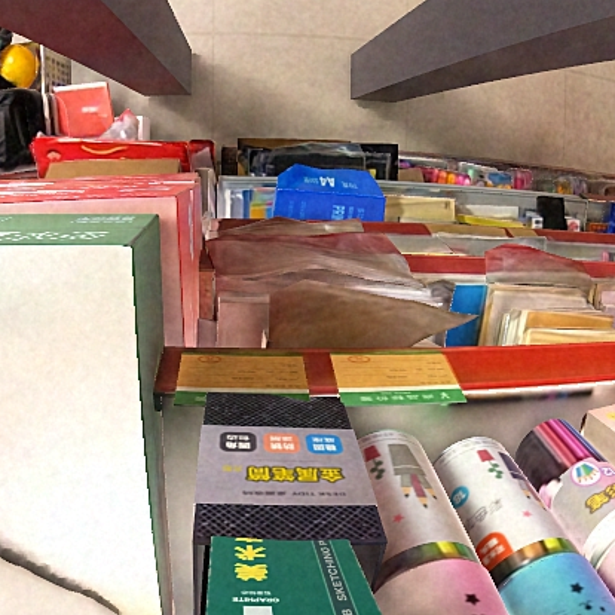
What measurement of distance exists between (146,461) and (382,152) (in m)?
1.127

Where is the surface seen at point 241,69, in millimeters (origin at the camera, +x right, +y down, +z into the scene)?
(-180, -707, 1439)

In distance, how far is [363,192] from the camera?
0.990m

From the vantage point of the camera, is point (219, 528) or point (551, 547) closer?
point (219, 528)

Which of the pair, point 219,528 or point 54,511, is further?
point 54,511

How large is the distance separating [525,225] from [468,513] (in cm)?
102.6

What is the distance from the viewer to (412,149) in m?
1.581

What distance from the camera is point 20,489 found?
21.8cm

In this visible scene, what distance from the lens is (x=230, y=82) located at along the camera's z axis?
1448 millimetres

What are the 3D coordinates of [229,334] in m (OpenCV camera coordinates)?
(-0.063, 0.022, 0.422)

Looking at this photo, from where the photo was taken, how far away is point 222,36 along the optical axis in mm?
1401

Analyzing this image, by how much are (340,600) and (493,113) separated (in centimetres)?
171.9

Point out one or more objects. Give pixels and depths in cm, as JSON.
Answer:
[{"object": "price tag", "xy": [416, 382], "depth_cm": 29.1}, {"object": "green pencil box", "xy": [265, 614], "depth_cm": 12.8}]

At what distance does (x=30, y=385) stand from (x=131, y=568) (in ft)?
0.367

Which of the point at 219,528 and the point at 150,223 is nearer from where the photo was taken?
the point at 219,528

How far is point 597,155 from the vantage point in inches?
65.72

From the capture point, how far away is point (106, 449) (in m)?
0.216

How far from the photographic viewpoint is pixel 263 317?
421 millimetres
